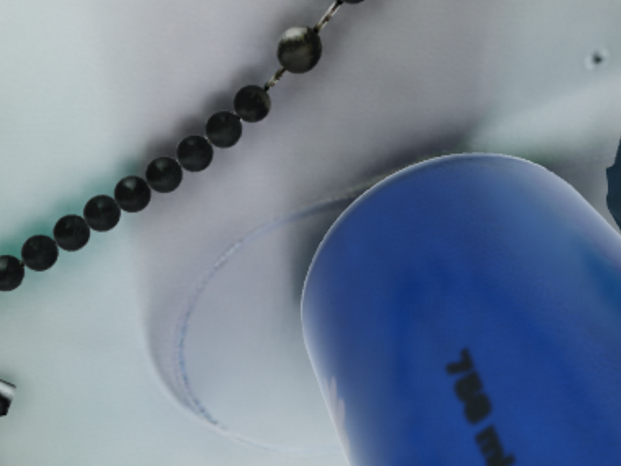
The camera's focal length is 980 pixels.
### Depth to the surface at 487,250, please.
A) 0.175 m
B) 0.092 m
A) 0.175 m

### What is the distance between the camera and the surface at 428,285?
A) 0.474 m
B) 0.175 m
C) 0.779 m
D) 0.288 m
B) 0.175 m

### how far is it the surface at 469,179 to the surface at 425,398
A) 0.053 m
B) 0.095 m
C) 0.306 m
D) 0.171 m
A) 0.053 m

